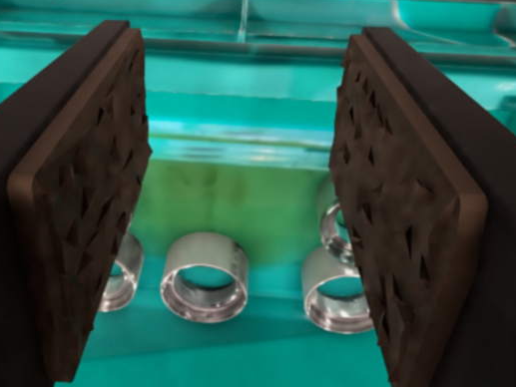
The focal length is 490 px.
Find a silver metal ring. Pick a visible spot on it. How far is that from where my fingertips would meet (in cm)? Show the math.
Where the fingertips would meet: pixel (241, 102), depth: about 8.2 cm
Silver metal ring: pixel (196, 301), depth: about 43.1 cm
Forward = object depth - fingertip depth = 43.1 - 8.2 = 34.9 cm
Right of the fingertips: about -1.8 cm
Down from the fingertips: about 14.3 cm
Straight-line distance = sqrt(forward^2 + right^2 + down^2) = sqrt(34.9^2 + (-1.8)^2 + 14.3^2) = 37.8 cm
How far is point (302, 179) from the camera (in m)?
0.38
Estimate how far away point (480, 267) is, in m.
0.04
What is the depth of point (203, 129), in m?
0.36
